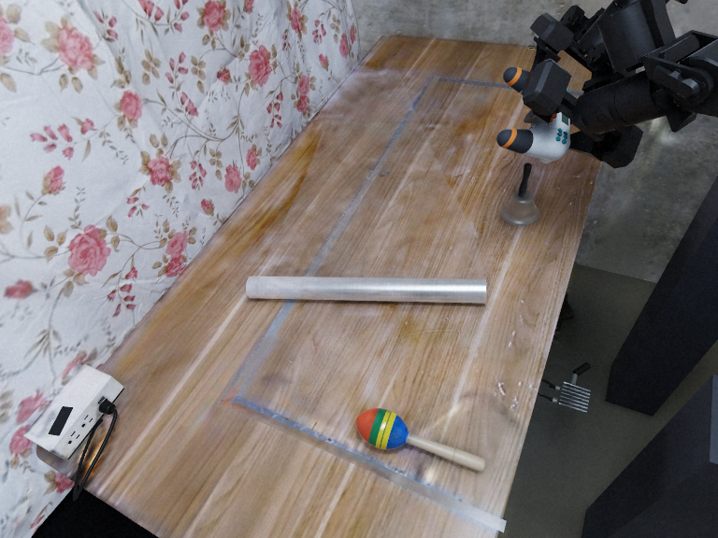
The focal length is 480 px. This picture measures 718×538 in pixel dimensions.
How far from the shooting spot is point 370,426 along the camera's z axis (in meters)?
0.693

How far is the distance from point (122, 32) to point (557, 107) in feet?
2.269

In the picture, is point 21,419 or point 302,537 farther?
point 21,419

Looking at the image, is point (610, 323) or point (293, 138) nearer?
point (293, 138)

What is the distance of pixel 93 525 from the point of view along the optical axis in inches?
38.71

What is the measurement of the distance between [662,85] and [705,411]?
0.502 metres

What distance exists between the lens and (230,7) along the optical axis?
0.988 m

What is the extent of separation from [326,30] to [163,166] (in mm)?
685

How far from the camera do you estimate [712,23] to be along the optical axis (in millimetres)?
1171

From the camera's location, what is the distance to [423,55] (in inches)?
56.92

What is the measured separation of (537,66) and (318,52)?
0.851m

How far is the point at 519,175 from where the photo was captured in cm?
105.8

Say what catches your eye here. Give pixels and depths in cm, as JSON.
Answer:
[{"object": "white power strip", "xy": [92, 398], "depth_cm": 79.9}, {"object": "bell", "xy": [522, 210], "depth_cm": 94.9}, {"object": "long silver cylinder", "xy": [373, 291], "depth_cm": 86.9}, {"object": "colourful maraca", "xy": [388, 431], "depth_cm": 68.7}]

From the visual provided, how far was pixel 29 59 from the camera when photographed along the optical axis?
0.661 m

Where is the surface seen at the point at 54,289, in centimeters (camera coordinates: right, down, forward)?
(-48.5, 3.2, 76.1)

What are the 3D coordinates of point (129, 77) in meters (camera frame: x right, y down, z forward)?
(-0.385, -0.323, 0.802)

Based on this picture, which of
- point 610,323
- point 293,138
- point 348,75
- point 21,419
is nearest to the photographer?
point 21,419

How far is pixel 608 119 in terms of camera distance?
58.5 centimetres
